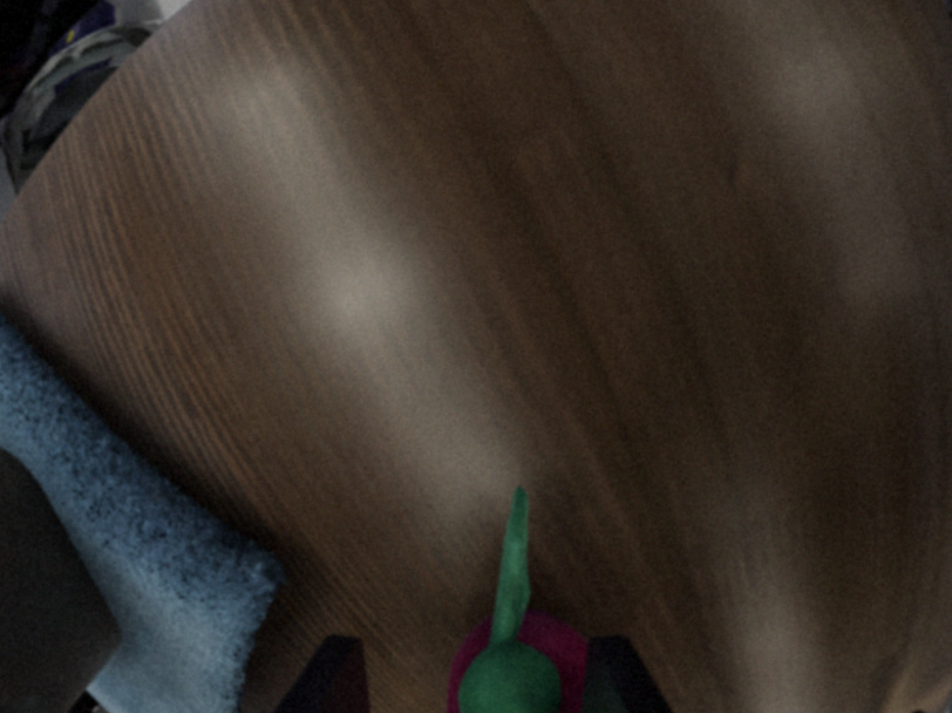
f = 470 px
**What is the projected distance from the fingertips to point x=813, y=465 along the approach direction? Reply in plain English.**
1.2 inches.

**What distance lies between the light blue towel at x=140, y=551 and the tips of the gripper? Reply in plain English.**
My estimate: 3.6 inches.

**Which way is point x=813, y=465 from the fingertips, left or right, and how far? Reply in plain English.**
My estimate is 3.6 inches to the right.

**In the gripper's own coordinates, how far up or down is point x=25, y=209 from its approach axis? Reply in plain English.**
Move the gripper 4.4 inches up.

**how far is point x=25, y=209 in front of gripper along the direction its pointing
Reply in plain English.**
Looks like 1.0 inches.

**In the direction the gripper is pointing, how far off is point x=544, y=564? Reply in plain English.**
Close to 1.8 inches.

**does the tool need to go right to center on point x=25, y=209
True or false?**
False

